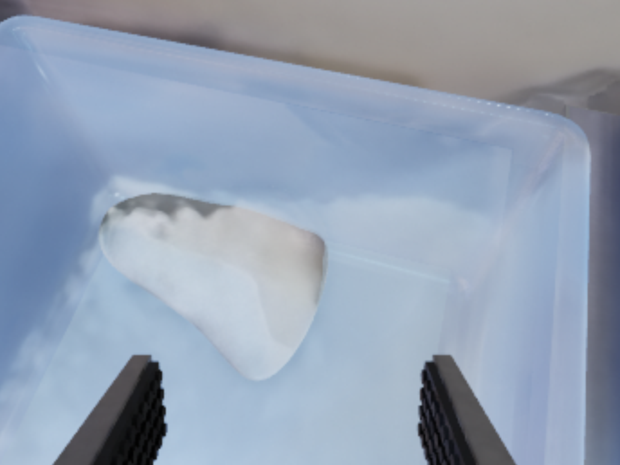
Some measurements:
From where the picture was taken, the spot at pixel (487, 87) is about 36.9cm away.
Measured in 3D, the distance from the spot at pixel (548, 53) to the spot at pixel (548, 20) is 2.5cm.
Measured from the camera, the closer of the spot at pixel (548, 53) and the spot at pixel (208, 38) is the spot at pixel (548, 53).
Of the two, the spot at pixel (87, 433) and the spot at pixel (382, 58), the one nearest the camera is the spot at pixel (87, 433).
